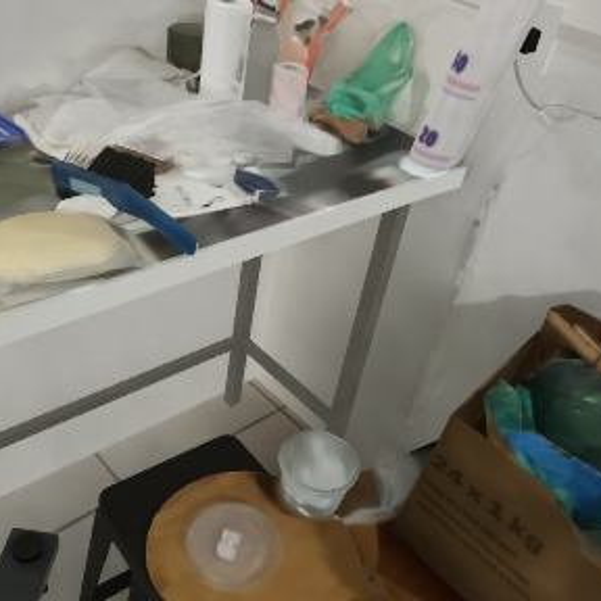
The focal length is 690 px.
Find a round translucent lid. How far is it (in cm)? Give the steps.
Position in the image: (226, 551)
Edges: (186, 546), (269, 546)
Apparent size = 269 - 186 = 83 px
True size ~ 11.7 cm
Depth = focal length * true size / apparent size = 690 * 11.7 / 83 = 97.3 cm
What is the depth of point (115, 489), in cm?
104.7
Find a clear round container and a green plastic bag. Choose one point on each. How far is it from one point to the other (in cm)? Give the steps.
Clear round container: pixel (332, 466), depth ~ 108.2 cm
Green plastic bag: pixel (380, 101), depth ~ 114.0 cm
Offset across the image ~ 59.6 cm
Depth offset = 114.0 - 108.2 = 5.8 cm
Straight-line distance = sqrt(offset across the image**2 + depth offset**2) = sqrt(59.6**2 + 5.8**2) = 59.9 cm
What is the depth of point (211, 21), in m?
0.967
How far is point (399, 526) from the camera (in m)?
1.024
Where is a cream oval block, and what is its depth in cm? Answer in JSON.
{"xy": [74, 245], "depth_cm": 72.0}
